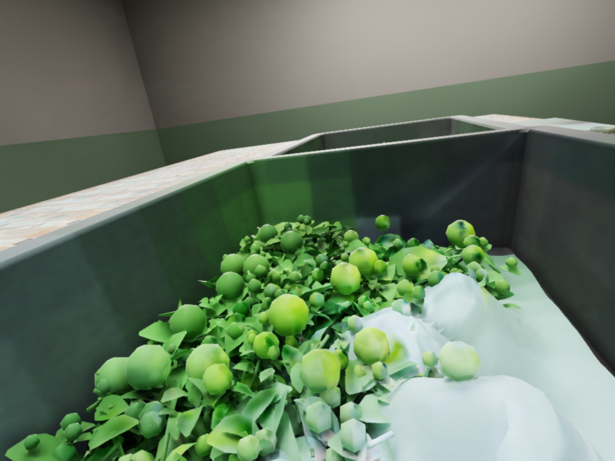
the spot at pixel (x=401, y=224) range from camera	281 mm.
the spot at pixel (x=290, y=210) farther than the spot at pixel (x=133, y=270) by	144 mm.
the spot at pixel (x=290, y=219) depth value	302 mm.
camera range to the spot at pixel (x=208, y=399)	109 mm.
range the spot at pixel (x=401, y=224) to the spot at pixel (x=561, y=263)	115 mm.
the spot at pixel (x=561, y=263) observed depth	187 mm.
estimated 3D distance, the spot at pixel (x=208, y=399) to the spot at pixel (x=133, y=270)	77 mm.
